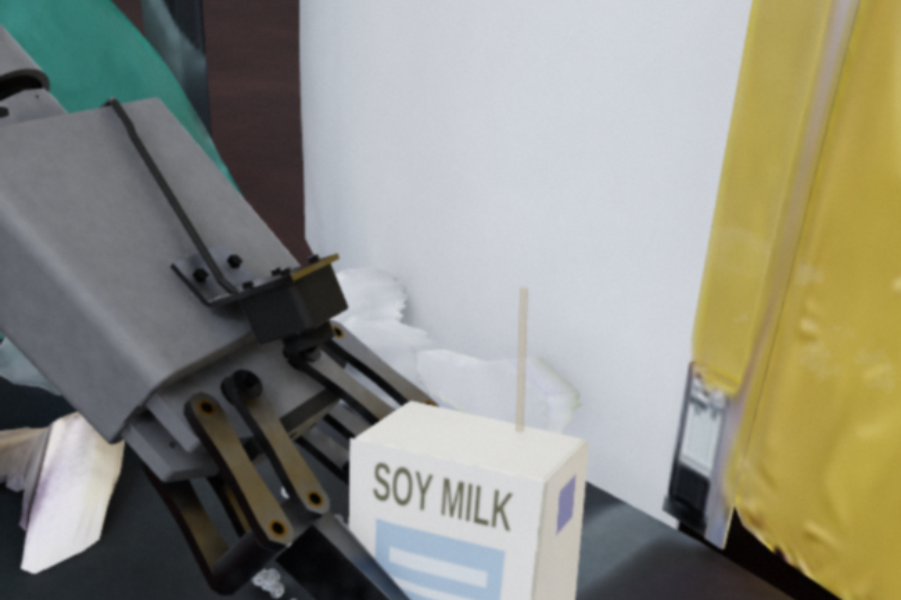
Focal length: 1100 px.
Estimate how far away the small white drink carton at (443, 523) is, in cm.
35.6
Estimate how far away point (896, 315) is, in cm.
48.7
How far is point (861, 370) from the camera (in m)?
0.508
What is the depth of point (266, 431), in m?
0.346
